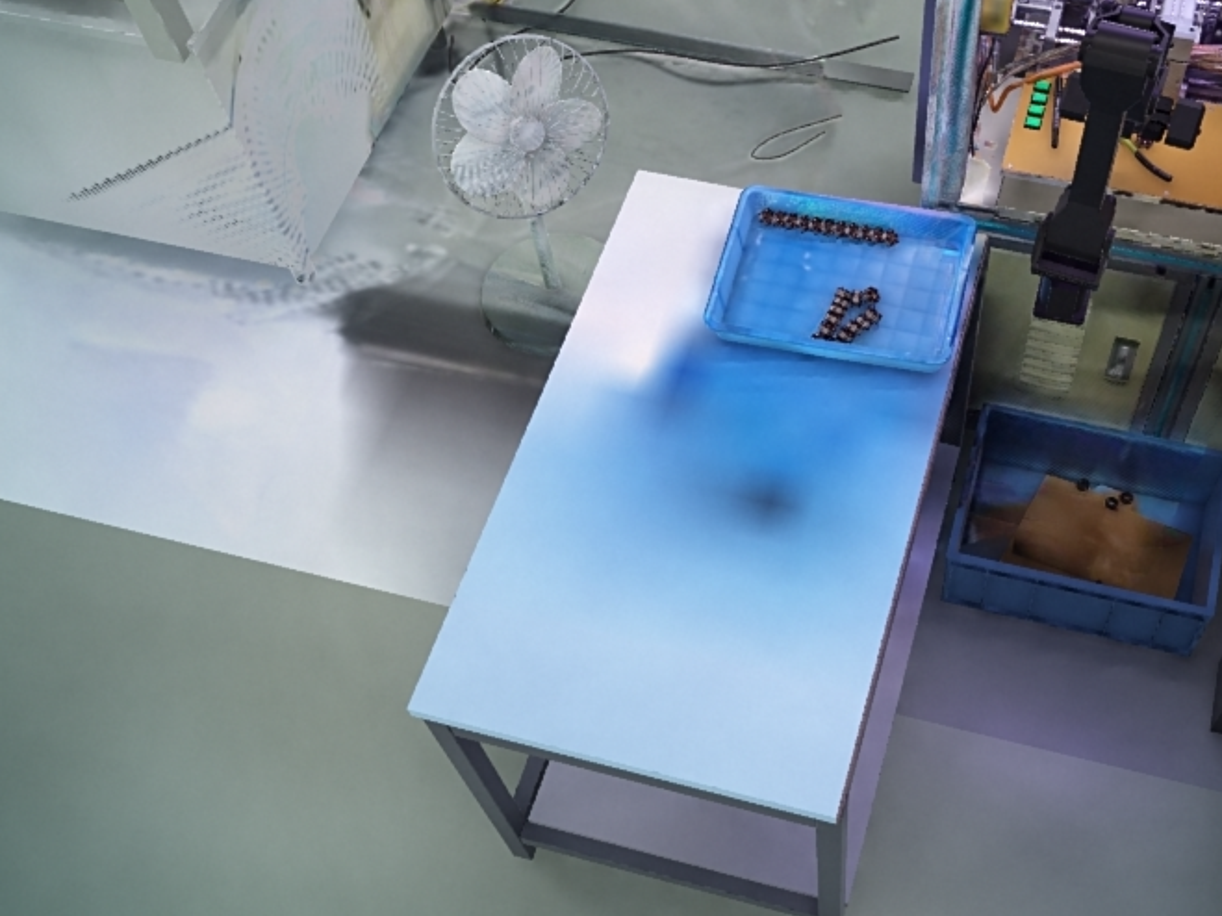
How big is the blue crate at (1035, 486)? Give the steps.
True span: about 48.4 cm
Edge pixels: (958, 502), (1221, 557)
Apparent span = sqrt((1221 - 958)^2 + (557 - 502)^2) = 269 px
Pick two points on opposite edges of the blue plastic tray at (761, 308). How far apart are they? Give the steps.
True span: about 38.4 cm
Edge pixels: (719, 258), (963, 296)
Apparent span = sqrt((963 - 719)^2 + (296 - 258)^2) = 247 px
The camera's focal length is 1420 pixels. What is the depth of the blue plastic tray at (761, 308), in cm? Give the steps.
Depth = focal length * true span / apparent span = 1420 * 38.4 / 247 = 220.8 cm
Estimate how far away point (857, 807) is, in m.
2.388
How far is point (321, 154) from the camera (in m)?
3.014
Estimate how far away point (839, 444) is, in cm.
209.6
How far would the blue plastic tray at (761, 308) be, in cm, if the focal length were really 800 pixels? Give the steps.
Depth = focal length * true span / apparent span = 800 * 38.4 / 247 = 124.4 cm
